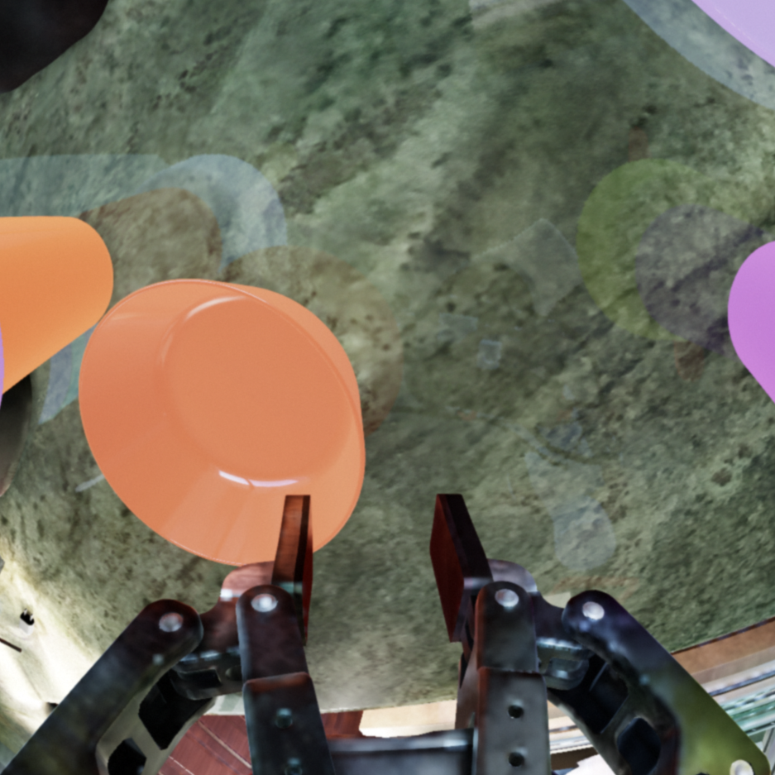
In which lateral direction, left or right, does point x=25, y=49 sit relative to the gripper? left
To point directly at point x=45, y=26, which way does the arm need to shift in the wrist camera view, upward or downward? up
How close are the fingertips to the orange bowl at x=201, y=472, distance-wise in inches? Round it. approximately 5 inches
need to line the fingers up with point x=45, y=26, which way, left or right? left
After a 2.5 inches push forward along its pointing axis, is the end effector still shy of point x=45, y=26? yes
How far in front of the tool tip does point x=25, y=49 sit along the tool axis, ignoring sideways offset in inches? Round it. approximately 4 inches
